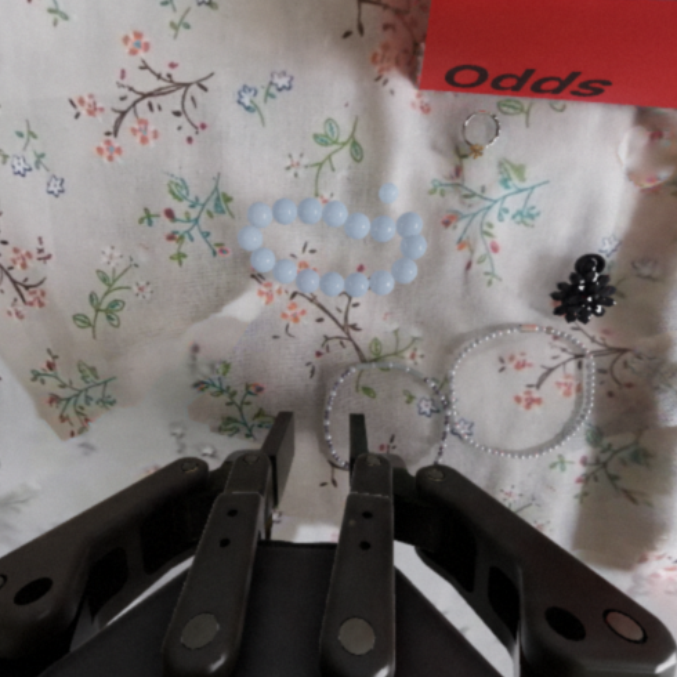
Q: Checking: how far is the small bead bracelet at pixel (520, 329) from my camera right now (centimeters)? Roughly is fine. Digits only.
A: 16
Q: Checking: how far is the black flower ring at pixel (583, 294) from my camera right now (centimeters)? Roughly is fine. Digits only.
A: 15
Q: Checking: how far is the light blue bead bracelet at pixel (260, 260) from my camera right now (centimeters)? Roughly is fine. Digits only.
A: 15
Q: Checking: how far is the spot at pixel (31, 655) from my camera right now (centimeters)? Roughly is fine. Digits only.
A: 7
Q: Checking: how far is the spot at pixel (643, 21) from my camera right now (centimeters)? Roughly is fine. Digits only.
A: 9
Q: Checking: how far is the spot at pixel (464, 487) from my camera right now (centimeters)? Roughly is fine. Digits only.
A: 10
